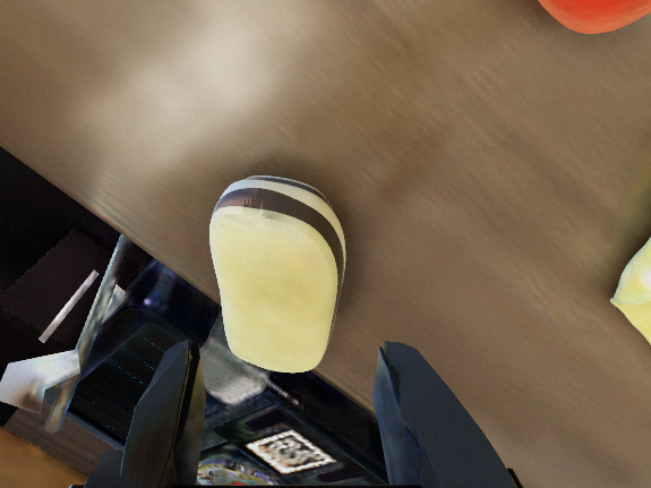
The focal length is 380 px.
Q1. Is the point at (x=534, y=154) out past 7 inches from the camera?
[A] No [B] Yes
A1. [A] No

Q2. The point at (x=96, y=331) — depth?
[A] 16.0 inches [B] 23.1 inches [C] 7.7 inches [D] 11.1 inches
A2. [C] 7.7 inches

Q3. For my depth test, please say which of the point at (x=349, y=409) and the point at (x=77, y=189) is the farther object.
[A] the point at (x=77, y=189) [B] the point at (x=349, y=409)
A3. [B] the point at (x=349, y=409)

Q4. the depth at the point at (x=420, y=276)?
[A] 12.8 inches [B] 6.8 inches
A4. [B] 6.8 inches

Q5. Need to know the nearer one: the point at (x=227, y=479) or the point at (x=260, y=186).
[A] the point at (x=260, y=186) [B] the point at (x=227, y=479)
A5. [A] the point at (x=260, y=186)

Q6. The point at (x=349, y=409) and the point at (x=227, y=479): distance?
[A] 7.3 inches [B] 4.5 inches [C] 11.6 inches
A6. [B] 4.5 inches

